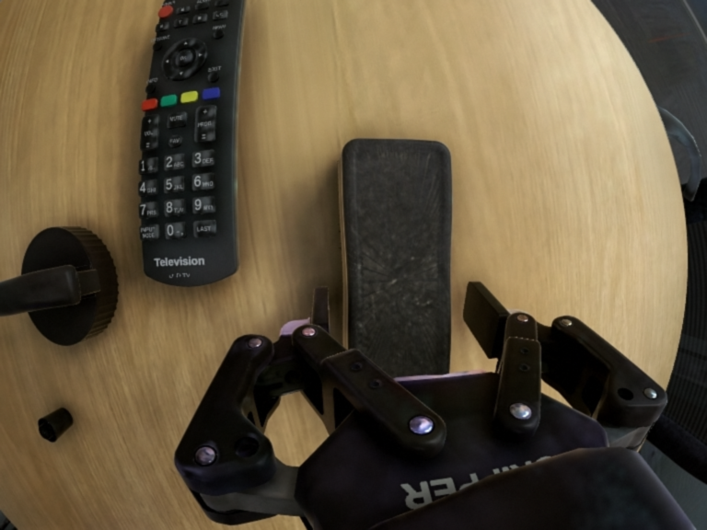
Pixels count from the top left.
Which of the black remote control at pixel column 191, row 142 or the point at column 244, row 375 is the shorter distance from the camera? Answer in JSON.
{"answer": "point at column 244, row 375"}
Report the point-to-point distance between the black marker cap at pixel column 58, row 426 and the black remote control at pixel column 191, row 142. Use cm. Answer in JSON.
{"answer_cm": 20.2}
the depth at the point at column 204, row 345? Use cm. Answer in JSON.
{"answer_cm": 17.2}
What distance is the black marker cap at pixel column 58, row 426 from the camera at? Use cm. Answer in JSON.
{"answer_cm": 15.1}
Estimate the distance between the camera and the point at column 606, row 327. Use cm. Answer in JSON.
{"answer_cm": 19.1}
